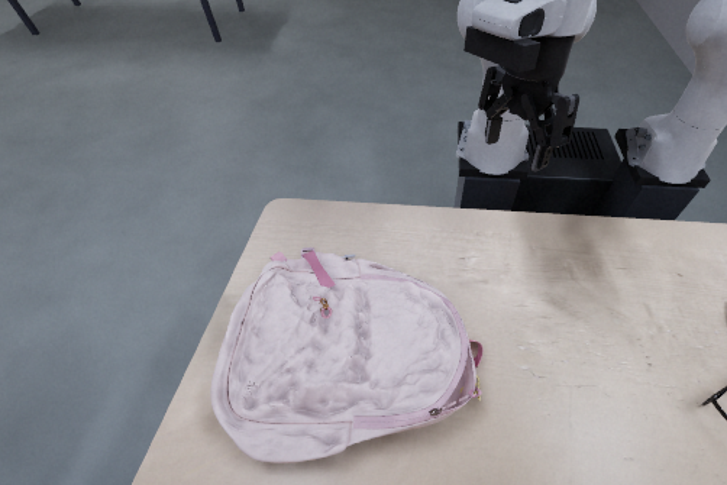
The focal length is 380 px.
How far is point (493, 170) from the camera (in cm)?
94.7
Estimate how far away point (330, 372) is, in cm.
60.5
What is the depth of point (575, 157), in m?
1.167
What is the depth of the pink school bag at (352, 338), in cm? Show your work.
True span ≈ 40.8 cm
Edges: (211, 382), (454, 307)
Span in pixels = √((454 − 211)² + (382 − 307)²) = 254 px
Distance = focal length × true span ÷ span in pixels = 380 × 40.8 ÷ 254 = 61.0 cm
